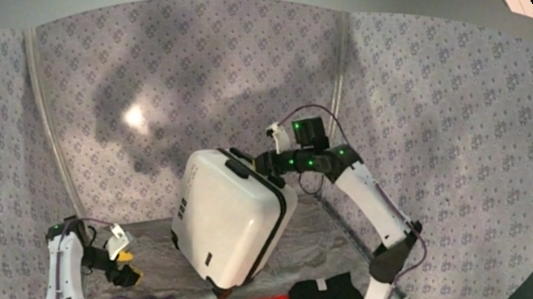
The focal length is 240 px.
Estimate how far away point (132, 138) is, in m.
0.85
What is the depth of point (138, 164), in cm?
91.5
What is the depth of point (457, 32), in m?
0.36
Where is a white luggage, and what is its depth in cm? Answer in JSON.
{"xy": [241, 224], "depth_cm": 54.3}
